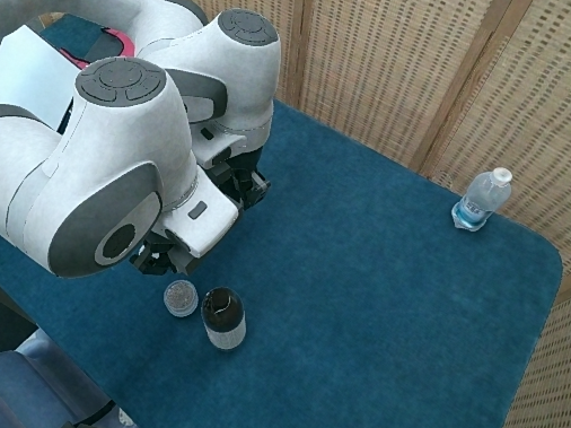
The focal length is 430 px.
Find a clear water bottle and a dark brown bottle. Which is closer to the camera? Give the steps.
Clear water bottle: at (480, 199), depth ≈ 75.6 cm
Dark brown bottle: at (216, 317), depth ≈ 60.6 cm
Depths: 60.6 < 75.6
Closer to the camera: dark brown bottle
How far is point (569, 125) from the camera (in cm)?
90.9
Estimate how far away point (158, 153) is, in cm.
35.0
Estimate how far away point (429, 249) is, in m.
0.831
